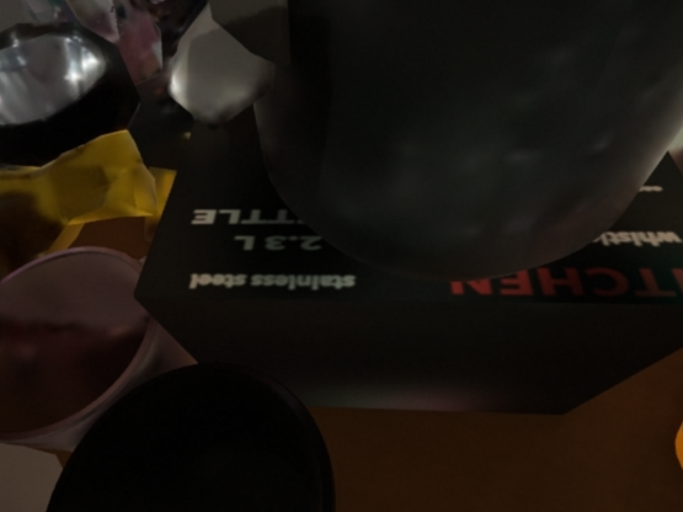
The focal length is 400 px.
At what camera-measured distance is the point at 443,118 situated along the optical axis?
0.250ft

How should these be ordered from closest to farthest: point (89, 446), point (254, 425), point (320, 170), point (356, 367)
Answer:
point (320, 170) < point (89, 446) < point (356, 367) < point (254, 425)

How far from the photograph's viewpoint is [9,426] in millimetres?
155

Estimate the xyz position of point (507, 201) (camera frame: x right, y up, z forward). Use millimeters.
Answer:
(36, 12, 89)

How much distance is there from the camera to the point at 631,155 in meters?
0.09

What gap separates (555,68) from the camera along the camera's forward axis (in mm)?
67

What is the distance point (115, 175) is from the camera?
0.24m

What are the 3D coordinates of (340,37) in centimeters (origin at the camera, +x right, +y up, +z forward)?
(0.0, 3.9, 7.3)

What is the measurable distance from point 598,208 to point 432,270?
0.138 ft

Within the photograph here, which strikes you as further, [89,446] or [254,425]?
[254,425]

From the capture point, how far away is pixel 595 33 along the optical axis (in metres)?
0.06

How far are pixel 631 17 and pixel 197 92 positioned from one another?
75 mm

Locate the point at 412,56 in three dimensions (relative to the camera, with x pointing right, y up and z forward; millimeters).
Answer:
(12, 34, 70)

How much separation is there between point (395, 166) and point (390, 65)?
0.02m

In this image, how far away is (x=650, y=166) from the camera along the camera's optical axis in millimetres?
99

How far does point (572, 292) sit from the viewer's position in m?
0.12

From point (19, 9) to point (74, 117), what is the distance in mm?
126

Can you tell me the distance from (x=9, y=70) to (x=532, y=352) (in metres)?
0.37

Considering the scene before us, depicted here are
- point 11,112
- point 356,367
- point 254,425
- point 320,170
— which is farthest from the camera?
point 11,112

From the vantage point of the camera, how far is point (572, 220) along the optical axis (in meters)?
0.10

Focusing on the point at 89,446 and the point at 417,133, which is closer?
the point at 417,133

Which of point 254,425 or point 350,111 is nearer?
point 350,111

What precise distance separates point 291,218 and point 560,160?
0.09m
